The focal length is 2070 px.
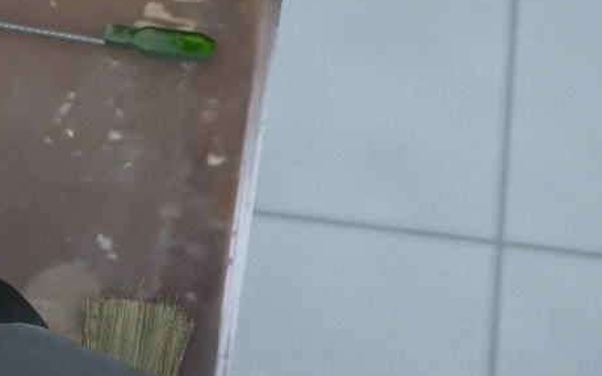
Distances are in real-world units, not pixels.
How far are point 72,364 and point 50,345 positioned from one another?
0.061ft

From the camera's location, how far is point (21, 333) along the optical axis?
0.517 meters

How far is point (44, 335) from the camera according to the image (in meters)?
0.511

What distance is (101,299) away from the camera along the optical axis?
0.979m

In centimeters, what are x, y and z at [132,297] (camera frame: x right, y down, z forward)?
(-8.0, 5.2, 98.5)

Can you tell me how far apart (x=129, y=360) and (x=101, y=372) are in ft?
1.645

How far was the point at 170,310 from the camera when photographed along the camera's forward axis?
98.8 cm

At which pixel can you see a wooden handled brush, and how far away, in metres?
[151, 325], 0.979 metres

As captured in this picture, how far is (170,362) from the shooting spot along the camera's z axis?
3.209ft

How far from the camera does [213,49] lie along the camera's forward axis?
102.9 centimetres

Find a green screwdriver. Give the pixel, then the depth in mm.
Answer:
(203, 49), 1027 mm

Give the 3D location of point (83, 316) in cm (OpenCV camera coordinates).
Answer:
(-10.3, 6.1, 98.1)

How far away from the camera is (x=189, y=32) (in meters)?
1.030

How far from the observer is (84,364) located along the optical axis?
19.01 inches
